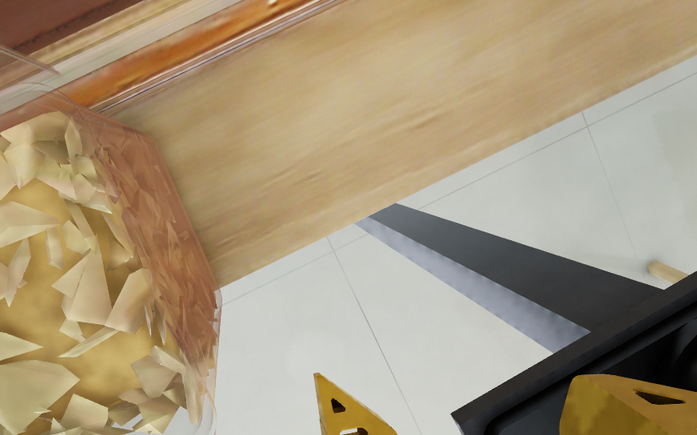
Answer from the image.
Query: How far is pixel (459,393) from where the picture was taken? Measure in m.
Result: around 1.354 m
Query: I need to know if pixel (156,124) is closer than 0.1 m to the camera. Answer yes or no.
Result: no
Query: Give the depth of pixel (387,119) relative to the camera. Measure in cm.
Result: around 25.4 cm
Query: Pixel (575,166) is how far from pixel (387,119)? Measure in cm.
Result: around 118.5 cm
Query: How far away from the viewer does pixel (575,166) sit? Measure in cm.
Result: around 134.1 cm
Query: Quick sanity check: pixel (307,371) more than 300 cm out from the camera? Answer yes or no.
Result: no
